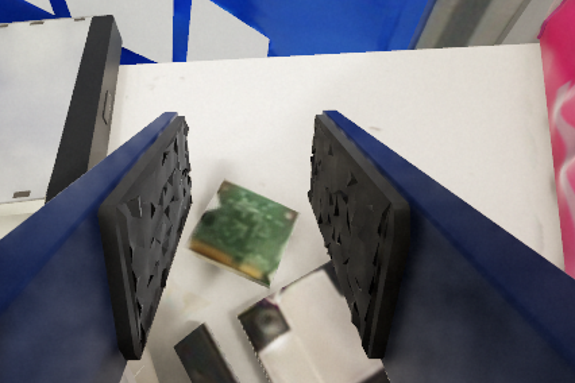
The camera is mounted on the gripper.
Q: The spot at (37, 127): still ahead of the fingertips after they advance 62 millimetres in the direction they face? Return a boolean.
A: False
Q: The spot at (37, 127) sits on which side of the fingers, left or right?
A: Left
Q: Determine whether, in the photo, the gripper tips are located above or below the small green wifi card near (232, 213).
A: Above
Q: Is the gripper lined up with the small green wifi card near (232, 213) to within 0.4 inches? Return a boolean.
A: False
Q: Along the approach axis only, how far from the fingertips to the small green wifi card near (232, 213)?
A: 0.9 centimetres
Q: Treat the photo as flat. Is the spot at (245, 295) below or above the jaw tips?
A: Below
